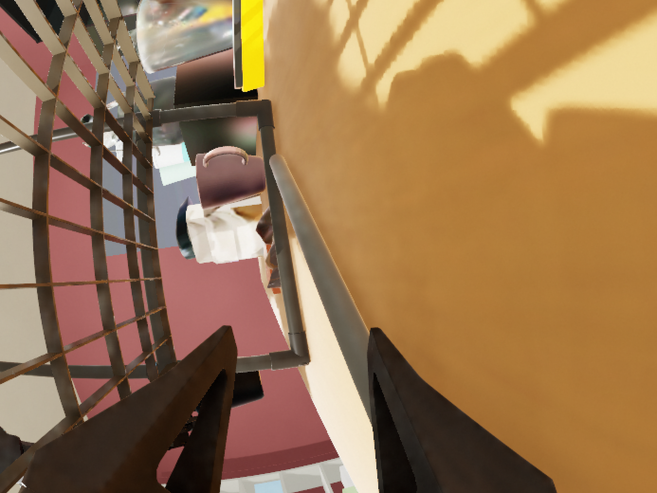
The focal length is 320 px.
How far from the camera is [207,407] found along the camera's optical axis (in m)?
0.088

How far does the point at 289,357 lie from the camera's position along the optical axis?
287 millimetres

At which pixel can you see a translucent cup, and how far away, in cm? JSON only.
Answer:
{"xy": [183, 18], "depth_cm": 33.5}

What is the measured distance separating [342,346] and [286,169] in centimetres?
16.7

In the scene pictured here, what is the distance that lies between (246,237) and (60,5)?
582 millimetres

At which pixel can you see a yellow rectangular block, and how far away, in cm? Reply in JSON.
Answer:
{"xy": [254, 53], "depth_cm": 33.5}

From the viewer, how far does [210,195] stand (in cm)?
44.5

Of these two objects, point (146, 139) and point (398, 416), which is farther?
point (146, 139)

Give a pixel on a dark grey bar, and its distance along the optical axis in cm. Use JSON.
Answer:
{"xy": [333, 291], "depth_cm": 14.4}

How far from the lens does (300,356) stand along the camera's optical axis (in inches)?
11.41

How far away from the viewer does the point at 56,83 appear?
9.3cm

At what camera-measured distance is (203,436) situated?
82 millimetres

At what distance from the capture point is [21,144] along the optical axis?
77 millimetres

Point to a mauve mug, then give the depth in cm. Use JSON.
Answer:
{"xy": [225, 167], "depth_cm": 44.3}

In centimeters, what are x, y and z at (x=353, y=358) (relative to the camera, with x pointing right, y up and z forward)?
(0.9, -4.3, 11.8)

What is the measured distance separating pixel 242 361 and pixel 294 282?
90 mm

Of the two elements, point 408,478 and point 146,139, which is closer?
point 408,478

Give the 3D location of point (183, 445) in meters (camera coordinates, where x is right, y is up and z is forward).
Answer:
(-0.222, -0.307, 0.397)

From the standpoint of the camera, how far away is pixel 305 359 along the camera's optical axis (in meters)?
0.290

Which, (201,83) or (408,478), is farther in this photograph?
(201,83)

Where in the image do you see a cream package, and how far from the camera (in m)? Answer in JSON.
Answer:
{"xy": [219, 248], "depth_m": 0.647}

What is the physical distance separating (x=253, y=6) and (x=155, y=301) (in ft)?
1.143
